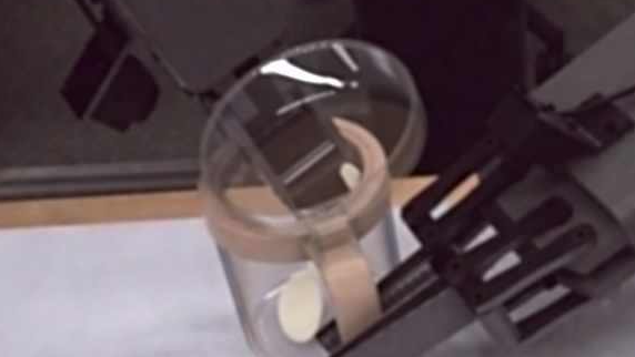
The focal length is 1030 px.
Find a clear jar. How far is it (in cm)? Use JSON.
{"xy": [286, 124], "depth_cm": 32.0}
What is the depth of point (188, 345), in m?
0.498
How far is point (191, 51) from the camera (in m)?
0.330
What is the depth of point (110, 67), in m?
0.356
